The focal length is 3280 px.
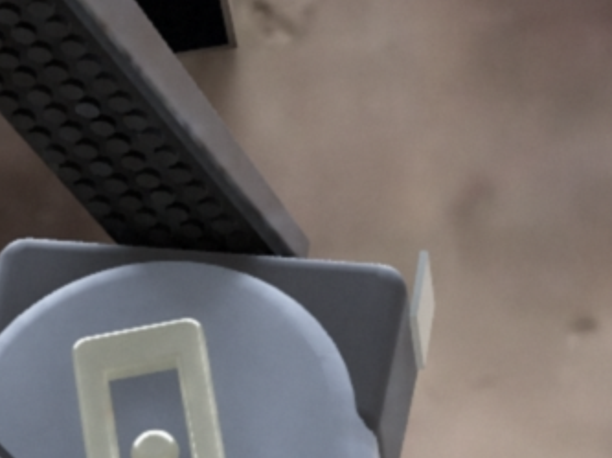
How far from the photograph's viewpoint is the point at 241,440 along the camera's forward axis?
409mm

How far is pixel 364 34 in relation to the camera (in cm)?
53.6

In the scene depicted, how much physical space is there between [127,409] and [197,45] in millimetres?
133

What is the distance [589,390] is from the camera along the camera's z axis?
0.494m

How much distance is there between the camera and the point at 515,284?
0.506m

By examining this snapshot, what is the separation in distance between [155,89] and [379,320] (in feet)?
0.139

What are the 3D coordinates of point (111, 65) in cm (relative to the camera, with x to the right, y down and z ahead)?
(-2.4, -2.0, 39.9)

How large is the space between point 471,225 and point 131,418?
0.372 feet

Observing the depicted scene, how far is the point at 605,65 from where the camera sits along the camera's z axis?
52.7cm

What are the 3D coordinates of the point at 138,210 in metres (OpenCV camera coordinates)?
(-0.022, -0.002, 0.424)

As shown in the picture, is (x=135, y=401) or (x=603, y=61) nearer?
(x=135, y=401)

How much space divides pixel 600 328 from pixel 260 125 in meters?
0.067

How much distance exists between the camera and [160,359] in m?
0.414

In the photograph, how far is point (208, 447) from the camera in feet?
1.332

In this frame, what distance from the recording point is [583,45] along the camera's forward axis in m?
0.530

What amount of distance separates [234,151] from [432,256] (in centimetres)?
9.5

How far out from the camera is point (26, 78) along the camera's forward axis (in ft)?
1.321

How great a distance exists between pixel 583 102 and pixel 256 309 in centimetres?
11.9

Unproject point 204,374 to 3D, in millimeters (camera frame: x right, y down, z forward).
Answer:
(-13, 18, 412)

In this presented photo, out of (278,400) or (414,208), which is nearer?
(278,400)
